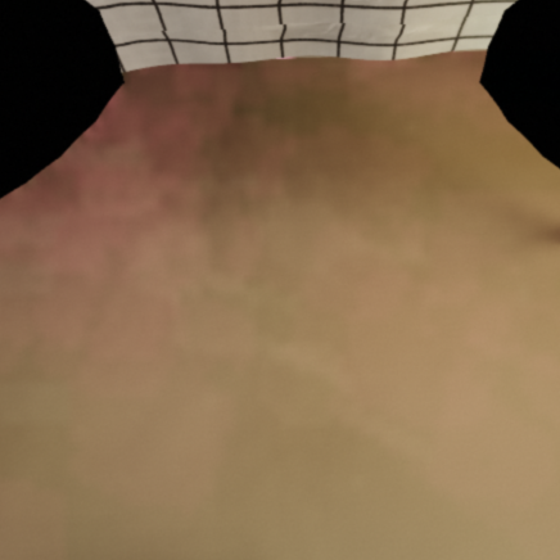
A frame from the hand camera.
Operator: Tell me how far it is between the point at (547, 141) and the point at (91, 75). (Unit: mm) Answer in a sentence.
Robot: In the real scene, the point at (547, 141) and the point at (91, 75) are separated by 14 mm, point to point.
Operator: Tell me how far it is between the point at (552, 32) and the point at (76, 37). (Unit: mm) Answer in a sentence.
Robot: In the real scene, the point at (552, 32) and the point at (76, 37) are separated by 14 mm, point to point.
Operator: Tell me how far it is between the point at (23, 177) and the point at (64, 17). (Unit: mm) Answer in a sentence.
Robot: In the real scene, the point at (23, 177) and the point at (64, 17) are separated by 5 mm, point to point.
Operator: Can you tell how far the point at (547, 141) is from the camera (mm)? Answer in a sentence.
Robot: From the lens, the point at (547, 141) is about 16 mm away.
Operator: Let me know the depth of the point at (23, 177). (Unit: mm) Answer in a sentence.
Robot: Looking through the camera, the point at (23, 177) is about 16 mm away.
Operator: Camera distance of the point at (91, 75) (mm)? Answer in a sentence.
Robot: The point at (91, 75) appears at a camera distance of 16 mm.
